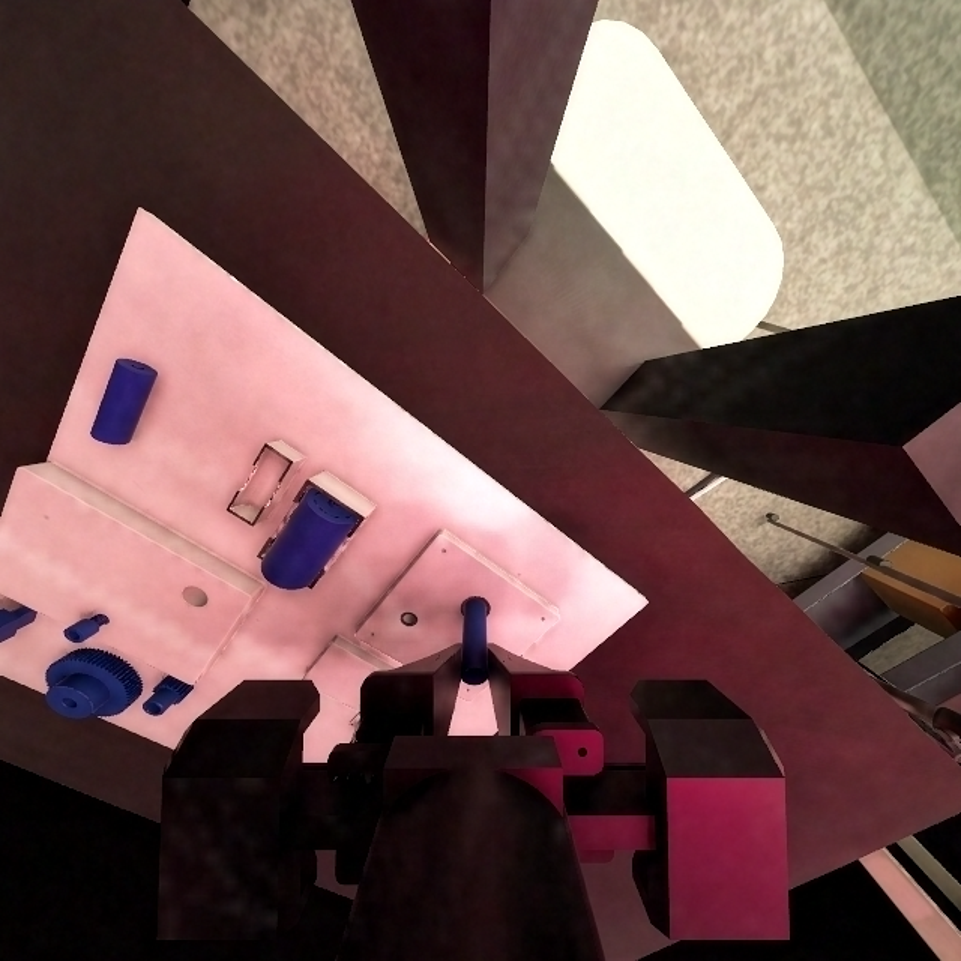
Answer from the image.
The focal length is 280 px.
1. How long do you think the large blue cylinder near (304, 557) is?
0.062 meters.
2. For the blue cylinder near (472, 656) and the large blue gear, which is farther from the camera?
The large blue gear.
